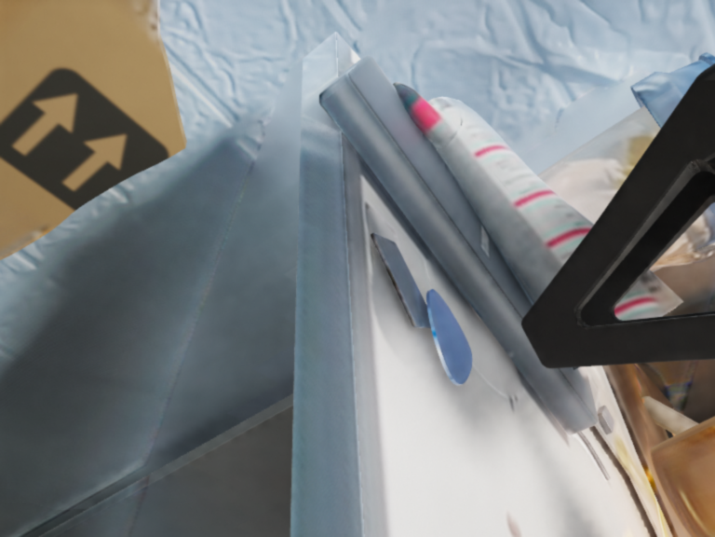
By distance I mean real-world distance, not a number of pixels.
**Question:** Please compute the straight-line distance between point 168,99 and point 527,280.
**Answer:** 15.0 cm

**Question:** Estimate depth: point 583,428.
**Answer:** 25.2 cm

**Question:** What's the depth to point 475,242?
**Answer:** 23.6 cm

